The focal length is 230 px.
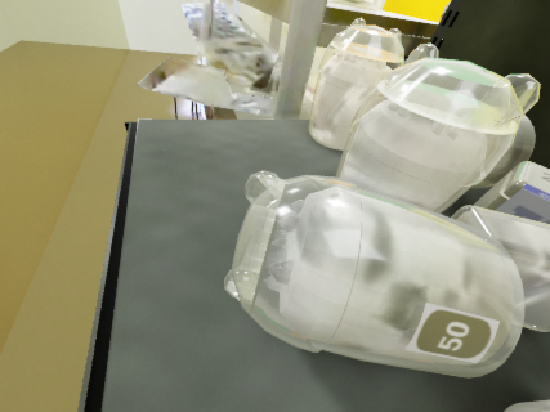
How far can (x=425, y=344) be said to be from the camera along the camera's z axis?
0.070 metres

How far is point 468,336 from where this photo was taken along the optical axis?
69mm

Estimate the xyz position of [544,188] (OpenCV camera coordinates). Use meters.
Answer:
(0.169, -0.011, 0.137)

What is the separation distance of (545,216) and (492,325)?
126 mm

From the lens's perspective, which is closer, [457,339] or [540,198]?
[457,339]

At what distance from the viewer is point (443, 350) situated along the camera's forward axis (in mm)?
71

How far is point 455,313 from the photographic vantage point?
0.068 m

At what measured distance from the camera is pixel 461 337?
69 millimetres

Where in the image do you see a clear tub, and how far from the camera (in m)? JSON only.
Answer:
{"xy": [392, 273], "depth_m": 0.069}

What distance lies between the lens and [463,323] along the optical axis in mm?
68

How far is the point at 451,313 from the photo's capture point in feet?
0.223

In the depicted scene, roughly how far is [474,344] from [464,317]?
10 millimetres

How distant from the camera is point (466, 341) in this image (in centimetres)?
6.9

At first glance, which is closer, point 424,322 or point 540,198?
point 424,322

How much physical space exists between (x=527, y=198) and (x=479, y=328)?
0.420 ft

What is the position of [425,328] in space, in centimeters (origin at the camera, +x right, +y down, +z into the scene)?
(4.8, 3.7, 6.8)
